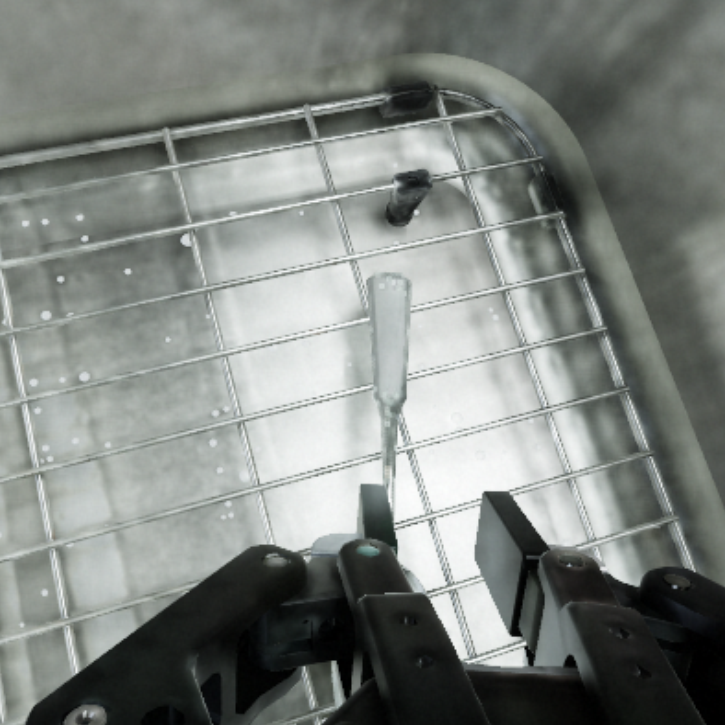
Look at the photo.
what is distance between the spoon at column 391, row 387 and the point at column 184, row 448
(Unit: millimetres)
90 millimetres.
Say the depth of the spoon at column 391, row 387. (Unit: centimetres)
23.2 centimetres.
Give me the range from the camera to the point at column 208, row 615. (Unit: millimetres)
95 millimetres.
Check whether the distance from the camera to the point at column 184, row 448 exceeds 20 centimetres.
Yes.
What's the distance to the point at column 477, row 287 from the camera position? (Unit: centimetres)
29.0 centimetres.
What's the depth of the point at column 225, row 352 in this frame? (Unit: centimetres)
23.2 centimetres.
